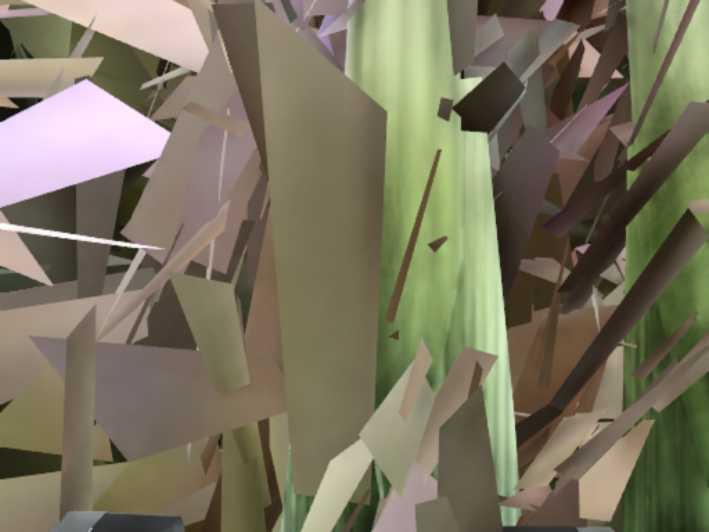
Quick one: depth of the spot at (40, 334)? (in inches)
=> 4.1 inches, roughly.
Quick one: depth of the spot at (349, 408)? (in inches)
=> 3.7 inches, roughly.
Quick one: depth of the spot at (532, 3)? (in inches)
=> 5.6 inches, roughly.
